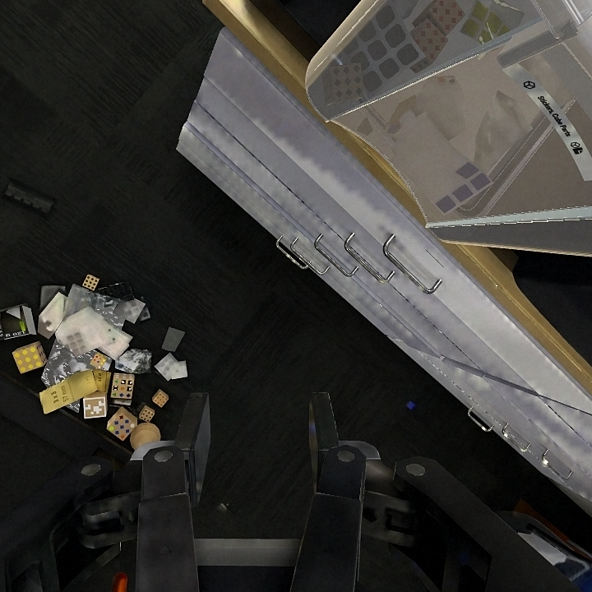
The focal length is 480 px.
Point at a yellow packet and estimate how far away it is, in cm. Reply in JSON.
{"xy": [73, 382], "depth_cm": 123.8}
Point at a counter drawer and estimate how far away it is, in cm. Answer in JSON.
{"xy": [552, 424], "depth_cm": 94.4}
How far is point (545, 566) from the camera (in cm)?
10.0
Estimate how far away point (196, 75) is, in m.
1.292
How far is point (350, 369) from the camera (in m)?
1.501
